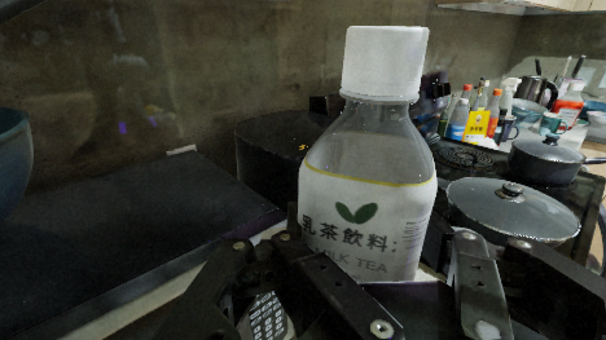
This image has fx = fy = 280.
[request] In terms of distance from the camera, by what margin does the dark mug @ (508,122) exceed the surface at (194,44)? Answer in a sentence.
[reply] That's about 29.9 inches.
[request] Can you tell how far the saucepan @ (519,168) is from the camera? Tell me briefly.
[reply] Looks like 36.7 inches.
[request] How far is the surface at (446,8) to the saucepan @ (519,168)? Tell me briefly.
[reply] 30.5 inches
